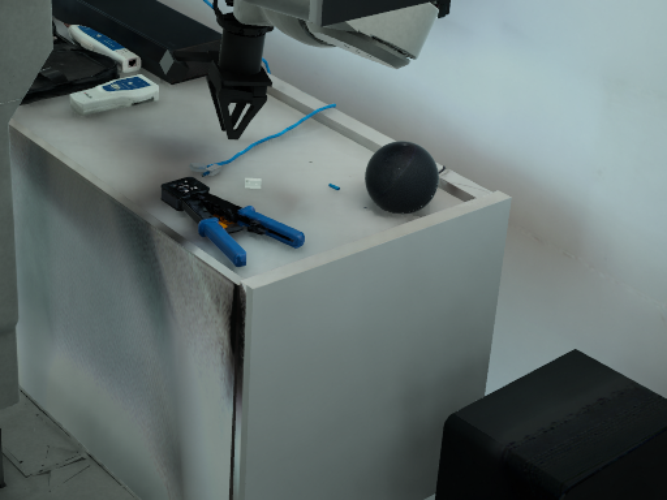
> Which object has the greater depth, pixel (143, 90) or pixel (124, 212)?
A. pixel (124, 212) B. pixel (143, 90)
B
> More than 2.4 m between the camera and the dark grey ball speaker at (407, 172)?
A. No B. Yes
A
> Depth of pixel (104, 289) from the viewer?
A. 1.97 m B. 4.06 m
A
> How far back from the lens is pixel (69, 283)?
A. 3.01 m B. 2.05 m
B
> How far does the camera sit from pixel (487, 300)?
A. 1.21 m B. 2.00 m C. 0.74 m D. 3.29 m
B
> Checking: how far is pixel (97, 198) from the dark grey ball speaker at (407, 172)?
A. 0.24 m B. 0.41 m
B
> How far apart are pixel (649, 462) and pixel (124, 212) in real space, point to point?
A. 3.40 m B. 0.36 m C. 0.76 m D. 1.61 m
C
